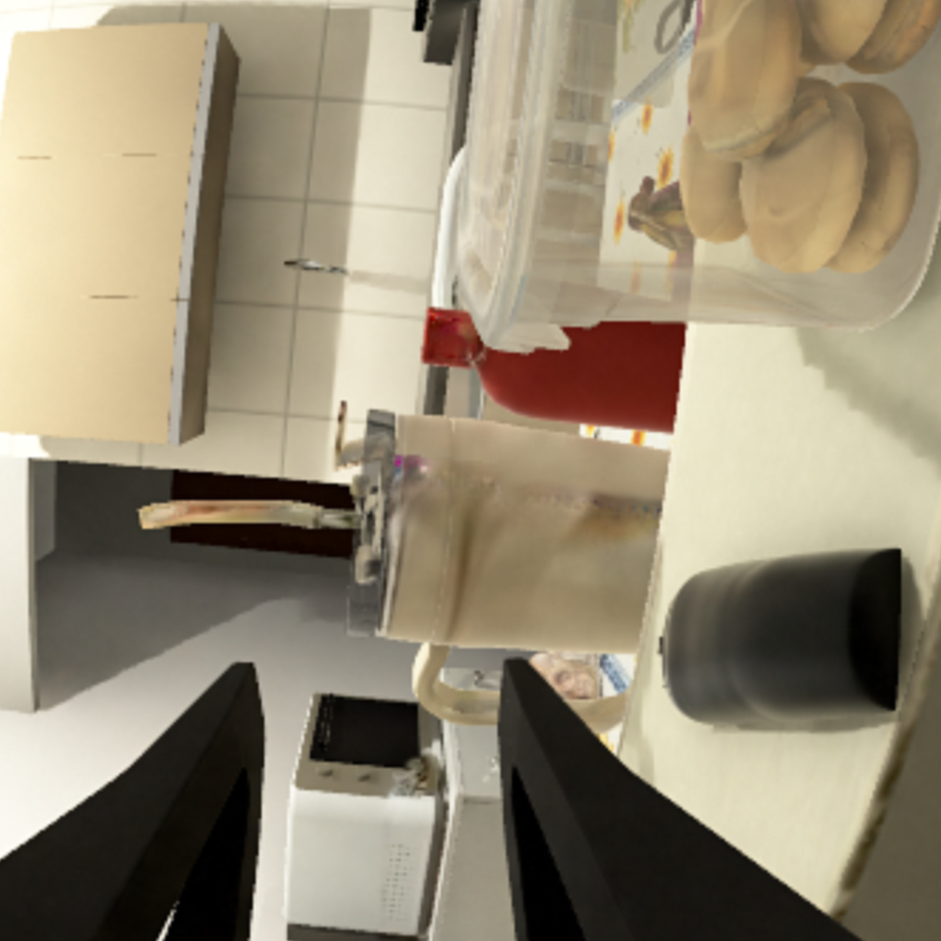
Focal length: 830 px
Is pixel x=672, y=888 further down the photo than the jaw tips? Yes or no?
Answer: Yes.
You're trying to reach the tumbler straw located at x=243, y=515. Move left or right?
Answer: My answer: left.
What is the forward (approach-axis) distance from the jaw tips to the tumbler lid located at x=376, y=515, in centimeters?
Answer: 19.7 centimeters from the fingertips.
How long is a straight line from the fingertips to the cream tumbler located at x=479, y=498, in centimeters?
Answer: The gap is 22.4 centimeters.
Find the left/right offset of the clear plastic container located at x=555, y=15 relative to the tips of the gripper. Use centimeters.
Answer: For the clear plastic container located at x=555, y=15: 2.5 centimeters right.
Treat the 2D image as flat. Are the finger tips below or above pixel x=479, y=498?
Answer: The finger tips appear below pixel x=479, y=498 in the 2D image.
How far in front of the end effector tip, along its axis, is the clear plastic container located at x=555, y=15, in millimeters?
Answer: Roughly 43 millimeters.
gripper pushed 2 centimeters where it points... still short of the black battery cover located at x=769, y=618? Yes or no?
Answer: yes
